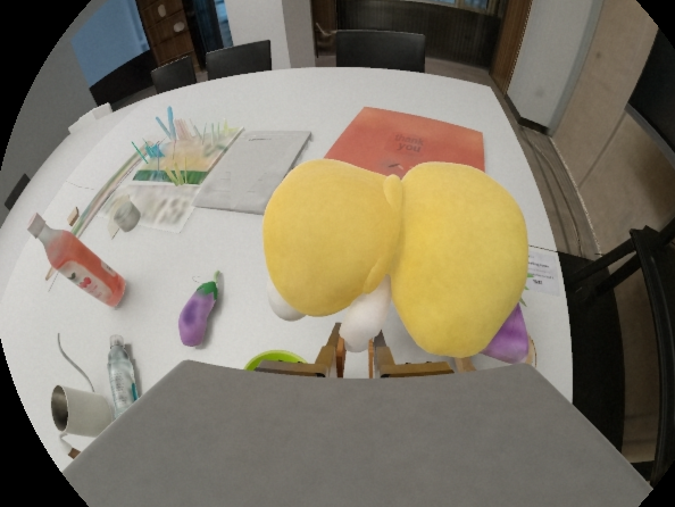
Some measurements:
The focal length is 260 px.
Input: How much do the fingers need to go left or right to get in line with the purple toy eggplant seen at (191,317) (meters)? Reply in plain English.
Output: Seen from the wrist camera, the purple toy eggplant seen at (191,317) is offset from the fingertips by 0.218 m left.
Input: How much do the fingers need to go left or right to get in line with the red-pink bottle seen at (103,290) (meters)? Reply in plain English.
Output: Seen from the wrist camera, the red-pink bottle seen at (103,290) is offset from the fingertips by 0.423 m left.
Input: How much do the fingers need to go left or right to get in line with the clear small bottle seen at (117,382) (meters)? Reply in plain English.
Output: Seen from the wrist camera, the clear small bottle seen at (117,382) is offset from the fingertips by 0.333 m left.
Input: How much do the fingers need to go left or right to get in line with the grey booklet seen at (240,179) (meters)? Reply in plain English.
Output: Seen from the wrist camera, the grey booklet seen at (240,179) is offset from the fingertips by 0.231 m left.
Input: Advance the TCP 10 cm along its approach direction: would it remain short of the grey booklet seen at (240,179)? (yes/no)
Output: Yes.
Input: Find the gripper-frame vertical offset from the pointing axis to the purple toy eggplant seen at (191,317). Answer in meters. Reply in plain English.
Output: In the gripper frame, the vertical correction needed to align with the purple toy eggplant seen at (191,317) is 0.049 m down.
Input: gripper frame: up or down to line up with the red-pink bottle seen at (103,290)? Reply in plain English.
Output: For pointing at the red-pink bottle seen at (103,290), the required vertical shift in the gripper's own frame is down.
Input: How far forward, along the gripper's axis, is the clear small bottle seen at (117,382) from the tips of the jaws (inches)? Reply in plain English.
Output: Only counting the approach direction, the clear small bottle seen at (117,382) is forward of the fingertip plane by 1.2 in.
